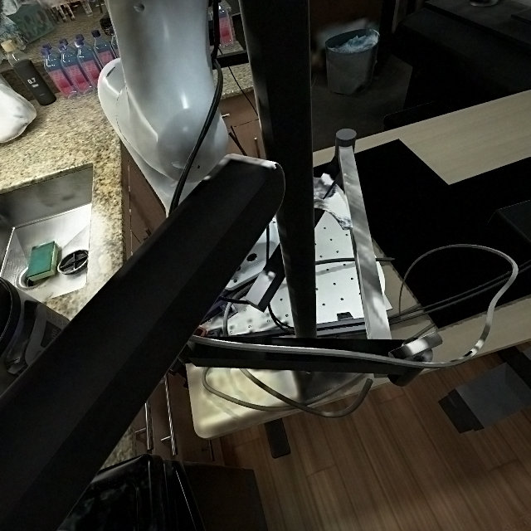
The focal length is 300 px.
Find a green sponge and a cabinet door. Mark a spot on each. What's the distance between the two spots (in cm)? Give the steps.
Green sponge: at (45, 259), depth ~ 94.7 cm
Cabinet door: at (141, 211), depth ~ 112.4 cm
Gap across the image ~ 29.0 cm
Depth gap = 112.4 - 94.7 = 17.7 cm
Distance = sqrt(gap across the image**2 + depth gap**2) = sqrt(29.0**2 + 17.7**2) = 34.0 cm
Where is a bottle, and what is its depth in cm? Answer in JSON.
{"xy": [26, 75], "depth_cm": 120.0}
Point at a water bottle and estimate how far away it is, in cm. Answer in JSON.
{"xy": [52, 70], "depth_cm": 121.0}
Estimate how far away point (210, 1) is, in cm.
133.2
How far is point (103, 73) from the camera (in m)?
0.42
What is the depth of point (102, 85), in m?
0.41
